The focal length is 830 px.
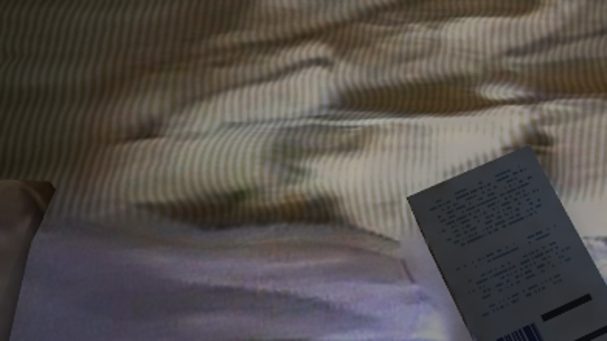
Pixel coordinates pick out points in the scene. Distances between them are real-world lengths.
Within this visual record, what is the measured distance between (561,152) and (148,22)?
439 millimetres

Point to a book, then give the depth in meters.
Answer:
(541, 309), 0.703 meters

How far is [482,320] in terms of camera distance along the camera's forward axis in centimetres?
70.6

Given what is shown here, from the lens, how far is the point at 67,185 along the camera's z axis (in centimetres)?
79.3

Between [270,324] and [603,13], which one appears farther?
[603,13]

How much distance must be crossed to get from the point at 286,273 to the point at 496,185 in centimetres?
20.8

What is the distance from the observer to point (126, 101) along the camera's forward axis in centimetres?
83.8

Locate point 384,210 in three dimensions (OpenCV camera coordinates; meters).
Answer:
(0.074, 0.036, 0.754)

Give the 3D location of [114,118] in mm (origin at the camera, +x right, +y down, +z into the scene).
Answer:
(-180, -49, 827)

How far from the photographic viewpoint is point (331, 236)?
2.456ft

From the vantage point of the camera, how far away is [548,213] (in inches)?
28.89

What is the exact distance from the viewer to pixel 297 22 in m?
0.857

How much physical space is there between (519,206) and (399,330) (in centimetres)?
15.7

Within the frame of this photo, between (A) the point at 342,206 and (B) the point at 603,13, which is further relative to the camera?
(B) the point at 603,13

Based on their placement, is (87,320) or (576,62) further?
(576,62)

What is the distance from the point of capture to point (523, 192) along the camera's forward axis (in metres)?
0.744

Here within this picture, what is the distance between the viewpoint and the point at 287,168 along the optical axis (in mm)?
779

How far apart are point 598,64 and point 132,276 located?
1.638 ft
